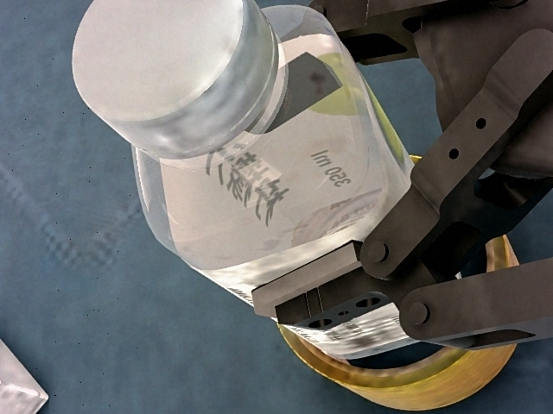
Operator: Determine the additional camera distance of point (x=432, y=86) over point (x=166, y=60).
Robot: 22.9 centimetres.
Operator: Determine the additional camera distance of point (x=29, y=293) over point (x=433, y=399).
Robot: 11.2 centimetres.
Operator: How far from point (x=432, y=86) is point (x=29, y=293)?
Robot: 22.5 centimetres.
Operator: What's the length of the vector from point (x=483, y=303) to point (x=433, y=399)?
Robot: 15.5 centimetres.
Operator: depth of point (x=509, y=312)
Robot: 18.6 centimetres.
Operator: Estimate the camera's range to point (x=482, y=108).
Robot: 19.5 centimetres.
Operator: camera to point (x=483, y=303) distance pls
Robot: 19.0 centimetres.
